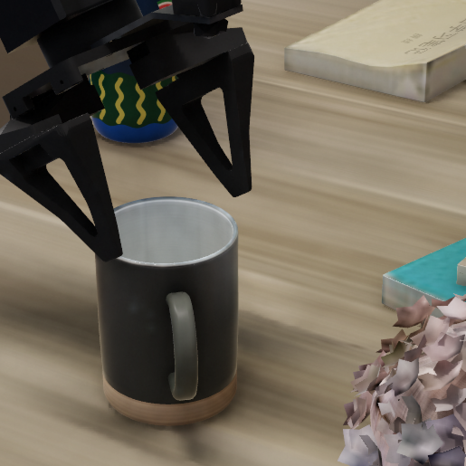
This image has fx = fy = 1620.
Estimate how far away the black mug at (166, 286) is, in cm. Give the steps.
Physical size ≈ 12.9 cm
Endpoints: (165, 196), (168, 426)
Size in pixels = √((168 - 165)² + (426 - 196)²) = 230 px
Depth = focal length × physical size / size in pixels = 1620 × 12.9 / 230 = 90.9 cm
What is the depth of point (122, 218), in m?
0.905
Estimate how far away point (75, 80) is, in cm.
80.8
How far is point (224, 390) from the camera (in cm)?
89.9
